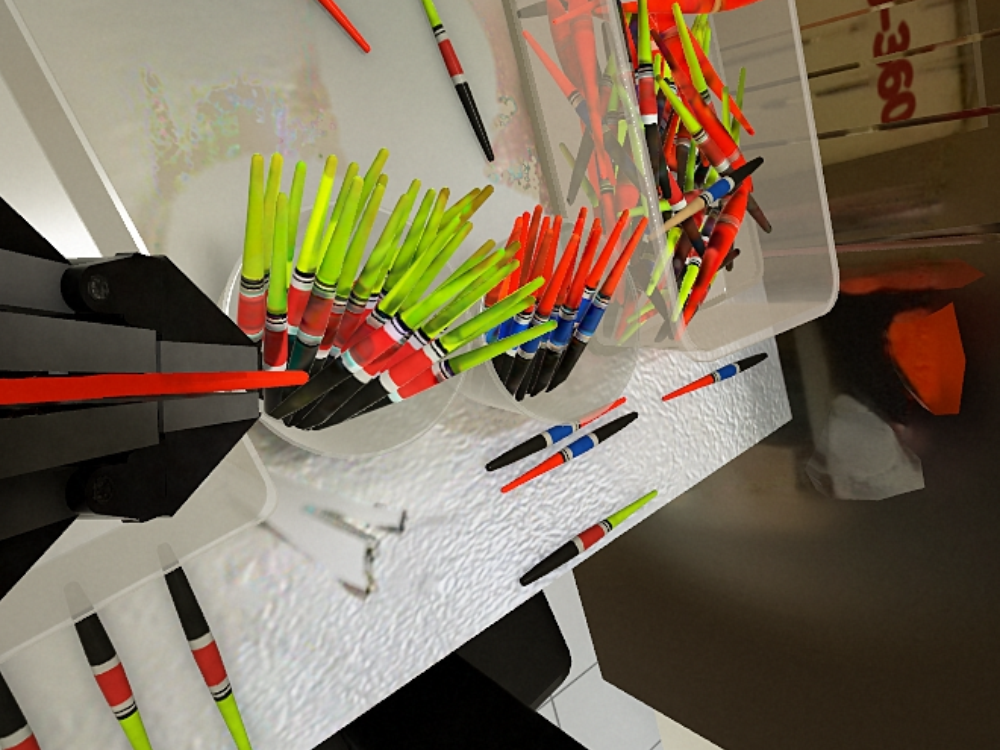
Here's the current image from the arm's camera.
**The float located at <175, 581> and the orange slab located at <937, 382>: which of them is farther from the lens?**
The orange slab.

**The orange slab located at <937, 382>, length end to end (metres)?**
0.097 metres.

